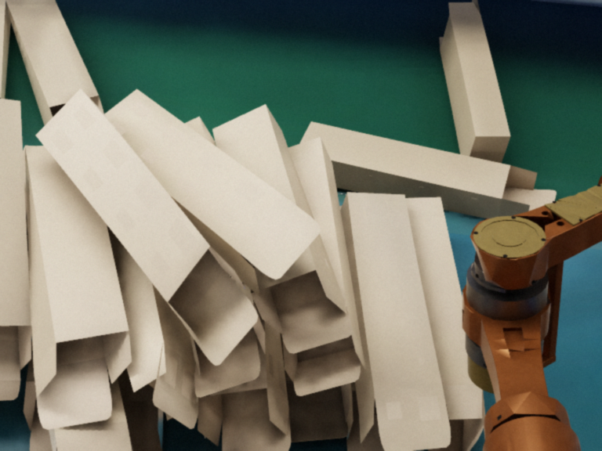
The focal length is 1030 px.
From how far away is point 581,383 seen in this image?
109.3 cm

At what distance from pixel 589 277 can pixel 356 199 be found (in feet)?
0.962

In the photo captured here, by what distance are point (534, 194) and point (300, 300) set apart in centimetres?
41.0

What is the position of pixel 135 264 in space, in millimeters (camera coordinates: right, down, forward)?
(-165, 39, 1018)

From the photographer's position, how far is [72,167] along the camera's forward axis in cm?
102.0

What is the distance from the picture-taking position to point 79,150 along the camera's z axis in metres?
1.021

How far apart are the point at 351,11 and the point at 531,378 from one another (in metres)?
0.928

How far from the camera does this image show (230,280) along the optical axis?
3.079 ft

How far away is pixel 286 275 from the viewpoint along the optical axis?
98.1 cm

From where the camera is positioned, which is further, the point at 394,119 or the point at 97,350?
the point at 394,119

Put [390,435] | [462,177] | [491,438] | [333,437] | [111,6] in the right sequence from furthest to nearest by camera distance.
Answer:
[111,6] → [462,177] → [333,437] → [390,435] → [491,438]

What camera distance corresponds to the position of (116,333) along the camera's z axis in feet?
3.177

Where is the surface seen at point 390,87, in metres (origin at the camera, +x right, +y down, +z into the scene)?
(0.126, -0.194, 1.435)

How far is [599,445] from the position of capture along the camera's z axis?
1041 millimetres

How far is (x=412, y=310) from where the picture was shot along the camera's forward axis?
104.5cm

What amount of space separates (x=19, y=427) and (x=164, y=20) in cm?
71.3

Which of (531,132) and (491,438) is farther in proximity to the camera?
(531,132)
